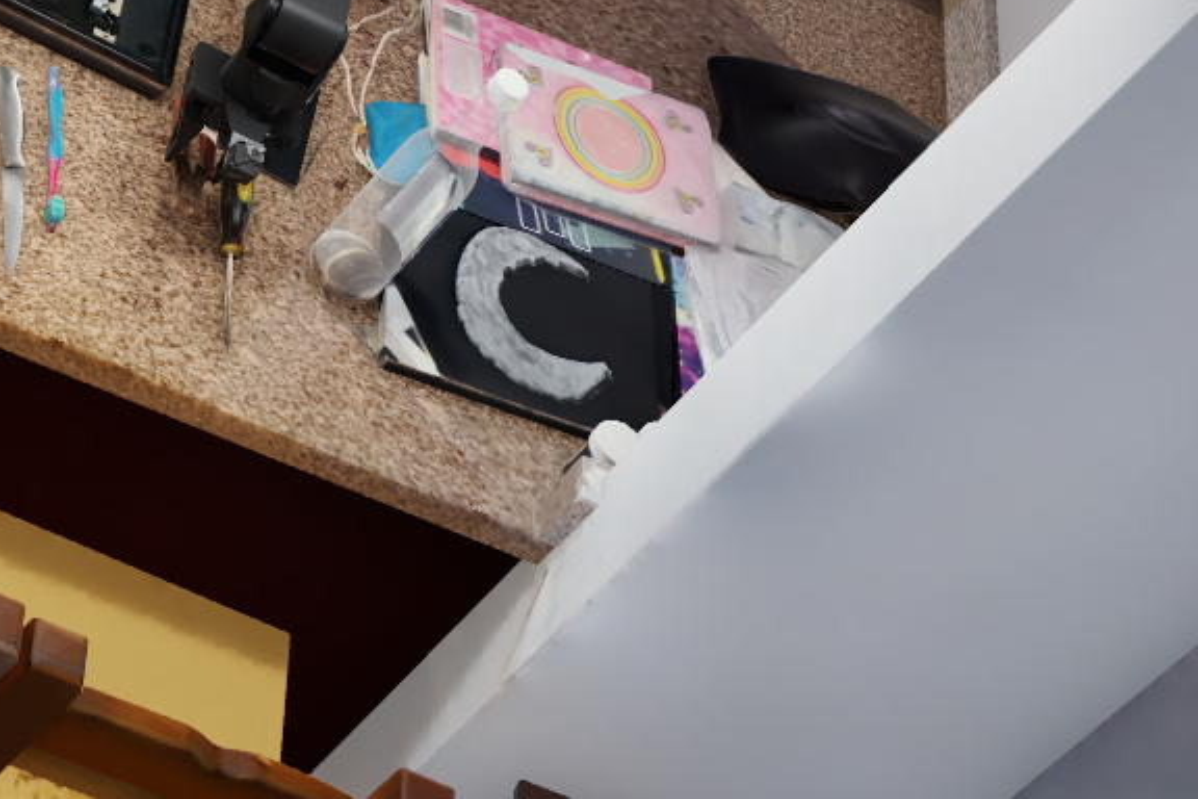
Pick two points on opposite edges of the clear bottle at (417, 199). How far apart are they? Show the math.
Physical size ~ 7.0 cm
Edge pixels: (381, 166), (443, 222)
Apparent size = sqrt((443 - 381)**2 + (222 - 166)**2) = 84 px
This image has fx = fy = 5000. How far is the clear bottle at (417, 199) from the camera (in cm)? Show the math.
Depth = focal length * physical size / apparent size = 5000 * 7.0 / 84 = 416.7 cm
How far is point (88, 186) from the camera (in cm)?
417.4
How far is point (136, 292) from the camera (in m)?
4.13
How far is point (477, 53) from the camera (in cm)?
450.8
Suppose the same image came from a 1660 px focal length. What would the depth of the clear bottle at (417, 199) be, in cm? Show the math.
Depth = focal length * physical size / apparent size = 1660 * 7.0 / 84 = 138.3 cm
